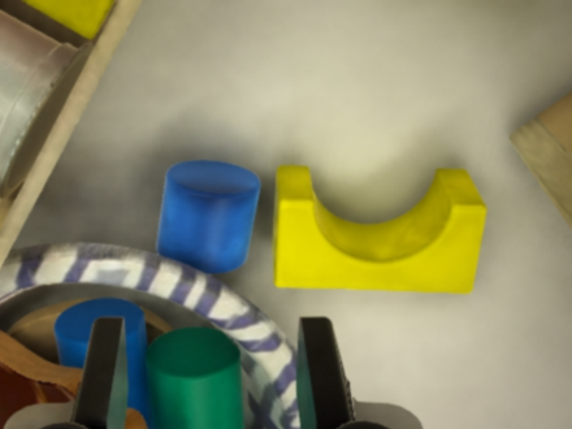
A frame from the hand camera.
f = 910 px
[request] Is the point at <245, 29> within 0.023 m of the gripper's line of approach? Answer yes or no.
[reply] No.
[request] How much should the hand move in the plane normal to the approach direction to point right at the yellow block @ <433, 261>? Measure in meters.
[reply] 0.066 m to the right / 0.016 m down.
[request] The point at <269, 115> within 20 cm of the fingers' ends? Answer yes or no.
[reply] Yes.
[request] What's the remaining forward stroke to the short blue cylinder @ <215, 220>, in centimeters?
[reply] 8.1 cm.
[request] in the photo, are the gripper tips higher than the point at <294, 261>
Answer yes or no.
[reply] No.
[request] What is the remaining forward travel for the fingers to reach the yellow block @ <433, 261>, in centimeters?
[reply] 7.7 cm.
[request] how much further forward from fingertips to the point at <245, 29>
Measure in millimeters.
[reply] 108 mm.
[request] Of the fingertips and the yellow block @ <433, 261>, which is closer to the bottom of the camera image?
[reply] The fingertips.
